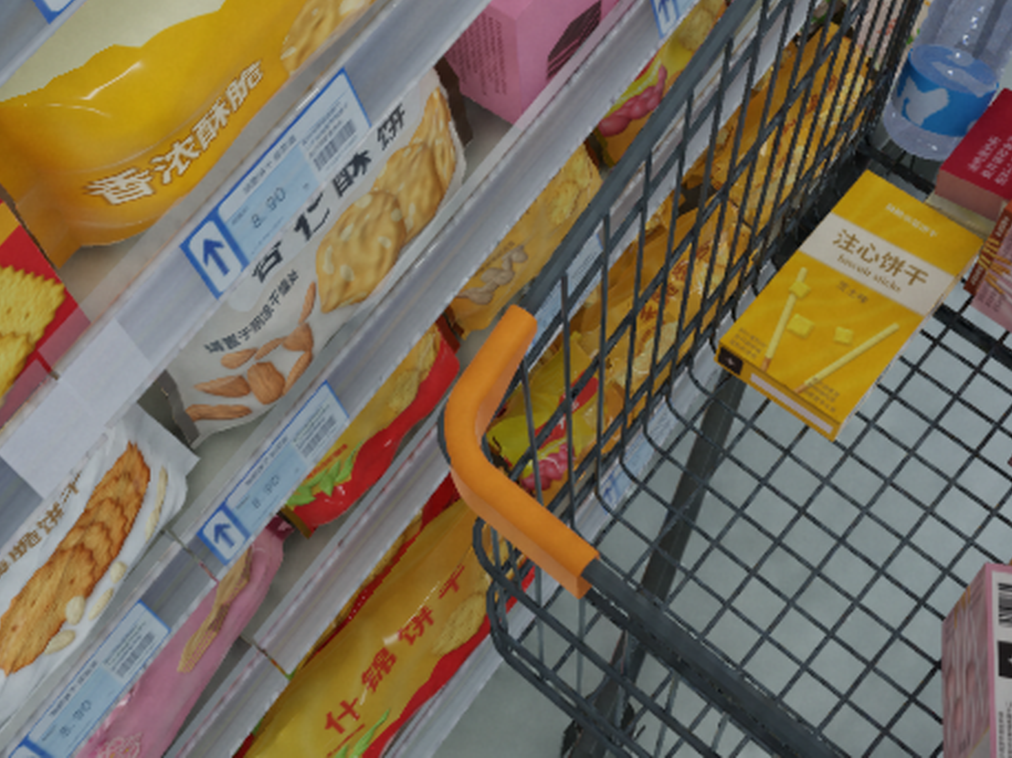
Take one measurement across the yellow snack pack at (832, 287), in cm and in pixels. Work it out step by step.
Physical size: about 8.2 cm
Endpoints: (792, 256), (907, 346)
Apparent size = sqrt((907 - 792)^2 + (346 - 256)^2) = 146 px
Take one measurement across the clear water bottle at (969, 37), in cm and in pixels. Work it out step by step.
Physical size: about 5.5 cm
Endpoints: (924, 17), (1011, 56)
Apparent size = sqrt((1011 - 924)^2 + (56 - 17)^2) = 95 px
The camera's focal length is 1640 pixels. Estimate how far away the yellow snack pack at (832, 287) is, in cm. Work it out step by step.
Depth = focal length * physical size / apparent size = 1640 * 8.2 / 146 = 92.1 cm
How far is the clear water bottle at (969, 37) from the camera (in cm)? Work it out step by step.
Depth = focal length * physical size / apparent size = 1640 * 5.5 / 95 = 94.9 cm
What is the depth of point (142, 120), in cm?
53.6
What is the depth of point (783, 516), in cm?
134.1
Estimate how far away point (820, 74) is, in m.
1.250
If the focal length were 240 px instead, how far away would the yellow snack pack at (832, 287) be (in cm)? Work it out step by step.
Depth = focal length * physical size / apparent size = 240 * 8.2 / 146 = 13.5 cm
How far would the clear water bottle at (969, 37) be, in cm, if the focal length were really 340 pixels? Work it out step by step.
Depth = focal length * physical size / apparent size = 340 * 5.5 / 95 = 19.7 cm
